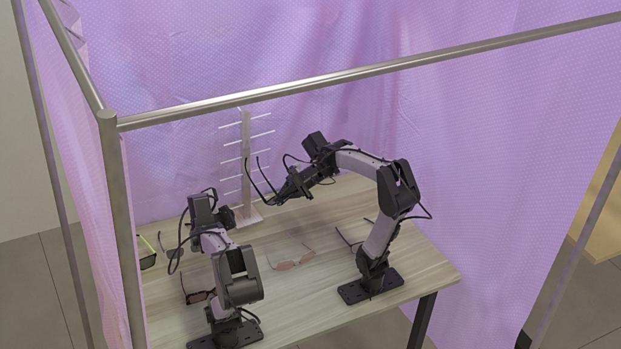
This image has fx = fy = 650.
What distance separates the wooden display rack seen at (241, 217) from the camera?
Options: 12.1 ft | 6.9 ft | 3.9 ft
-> 6.9 ft
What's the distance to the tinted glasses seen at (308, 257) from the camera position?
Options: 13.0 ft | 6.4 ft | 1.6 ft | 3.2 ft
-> 6.4 ft
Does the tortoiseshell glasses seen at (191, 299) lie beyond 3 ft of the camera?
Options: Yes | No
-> Yes
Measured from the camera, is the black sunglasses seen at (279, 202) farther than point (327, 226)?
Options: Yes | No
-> No
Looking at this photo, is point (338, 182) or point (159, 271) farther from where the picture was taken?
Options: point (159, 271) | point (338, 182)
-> point (338, 182)
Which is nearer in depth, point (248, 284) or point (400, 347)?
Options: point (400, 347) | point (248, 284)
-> point (248, 284)
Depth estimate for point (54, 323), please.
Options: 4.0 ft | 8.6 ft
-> 8.6 ft
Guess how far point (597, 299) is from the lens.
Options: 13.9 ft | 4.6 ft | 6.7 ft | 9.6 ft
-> 9.6 ft
